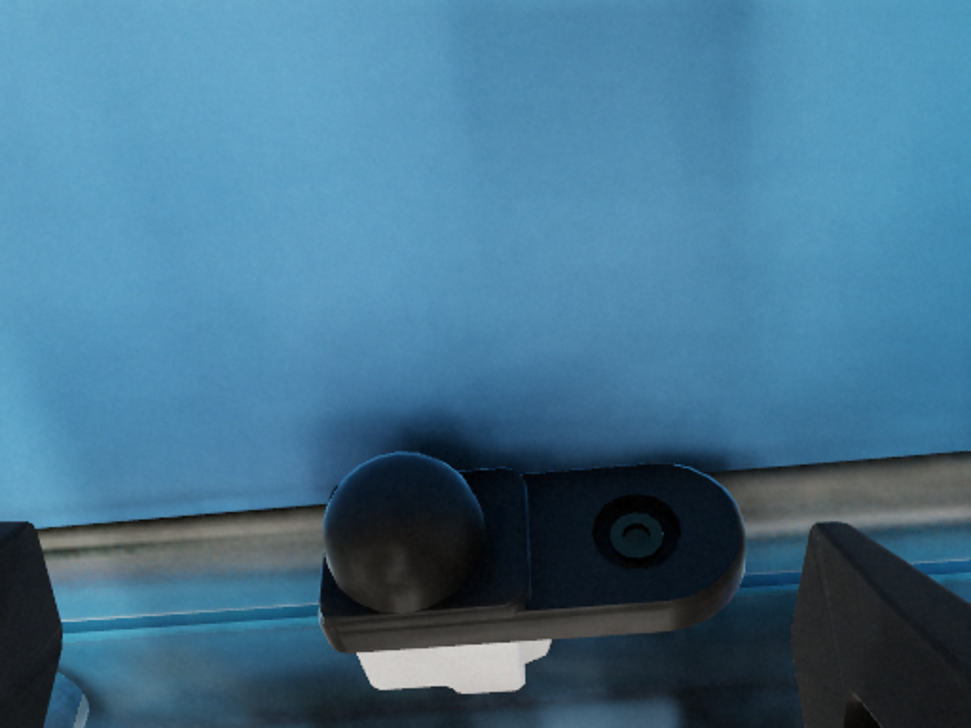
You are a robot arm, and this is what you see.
Lateral offset direction of the spot at x=693, y=461 relative to the TCP: left or right?
[A] right
[B] left
Answer: [A] right
Lateral offset direction of the spot at x=829, y=215 relative to the TCP: left or right?
[A] right
[B] left
Answer: [A] right
Lateral offset direction of the spot at x=18, y=146 relative to the TCP: left or right?
[A] left
[B] right
Answer: [A] left
Would the gripper still be short of the spot at x=693, y=461 after advancing 29 millimetres in the direction it points?
[A] No
[B] Yes
Answer: [B] Yes
